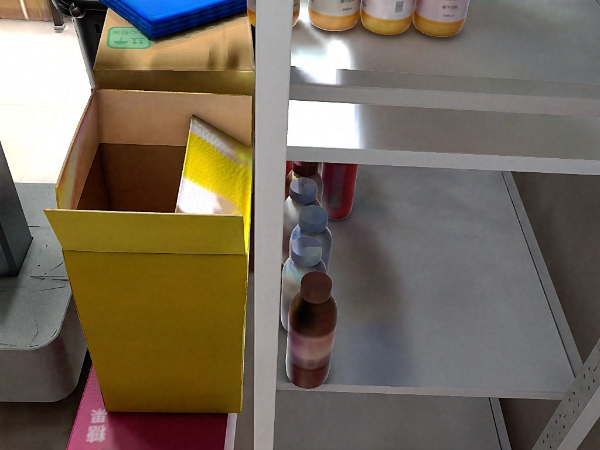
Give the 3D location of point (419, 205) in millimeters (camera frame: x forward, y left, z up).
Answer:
(1230, -231, 37)

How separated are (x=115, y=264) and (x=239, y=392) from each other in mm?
303

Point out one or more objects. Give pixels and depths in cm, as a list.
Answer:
- plum juice bottle (312, 345): 83.9 cm
- open yellow cardboard box (164, 352): 84.6 cm

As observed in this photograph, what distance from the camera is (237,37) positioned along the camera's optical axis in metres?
0.888

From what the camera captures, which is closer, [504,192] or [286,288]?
[286,288]

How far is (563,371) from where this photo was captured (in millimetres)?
965

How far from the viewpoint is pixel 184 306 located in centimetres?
78.0

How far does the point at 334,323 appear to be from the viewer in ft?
2.732

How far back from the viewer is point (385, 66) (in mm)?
766

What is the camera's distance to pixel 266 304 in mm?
731

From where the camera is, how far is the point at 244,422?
140.5cm

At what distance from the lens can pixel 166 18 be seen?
859 millimetres

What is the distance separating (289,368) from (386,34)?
1.549 ft

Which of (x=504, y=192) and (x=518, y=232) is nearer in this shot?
(x=518, y=232)

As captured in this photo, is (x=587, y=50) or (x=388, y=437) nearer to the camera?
(x=587, y=50)

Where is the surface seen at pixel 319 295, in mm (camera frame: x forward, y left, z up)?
(790, -24, -87)

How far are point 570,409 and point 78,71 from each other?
2144 millimetres

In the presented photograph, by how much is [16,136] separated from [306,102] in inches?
67.64
